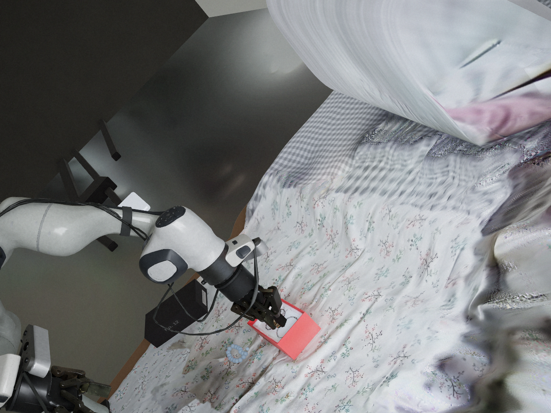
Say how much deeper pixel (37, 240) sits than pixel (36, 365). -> 1.6 feet.
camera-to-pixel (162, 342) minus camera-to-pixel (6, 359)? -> 3.4 feet.
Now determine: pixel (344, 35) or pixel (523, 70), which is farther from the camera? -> Pixel (344, 35).
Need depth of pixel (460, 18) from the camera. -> 5.6 feet.
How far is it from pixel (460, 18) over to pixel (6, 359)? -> 3.5 feet.
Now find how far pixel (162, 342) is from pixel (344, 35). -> 3.1 feet.
